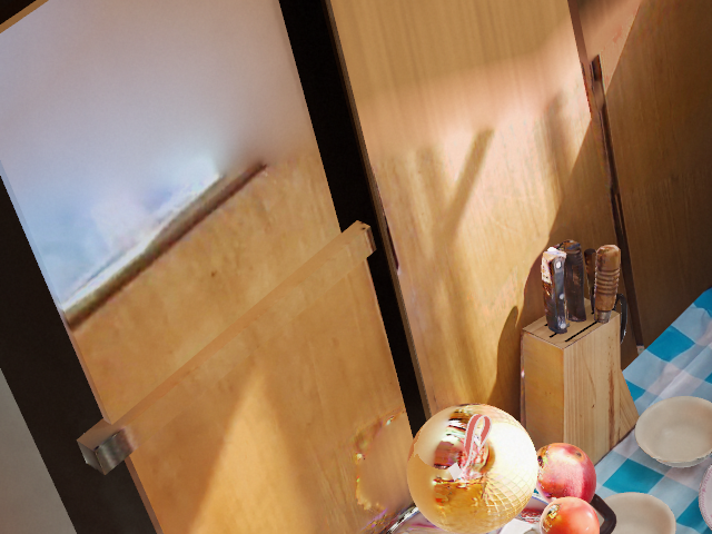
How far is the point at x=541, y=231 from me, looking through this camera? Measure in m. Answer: about 2.27 metres
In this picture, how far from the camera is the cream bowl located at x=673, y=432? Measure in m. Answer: about 2.40 metres
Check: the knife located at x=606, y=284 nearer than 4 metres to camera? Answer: yes
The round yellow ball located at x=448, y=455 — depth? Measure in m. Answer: about 2.14 metres
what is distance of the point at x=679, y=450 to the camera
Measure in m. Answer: about 2.38 metres
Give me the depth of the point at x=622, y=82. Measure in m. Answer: about 2.27 metres
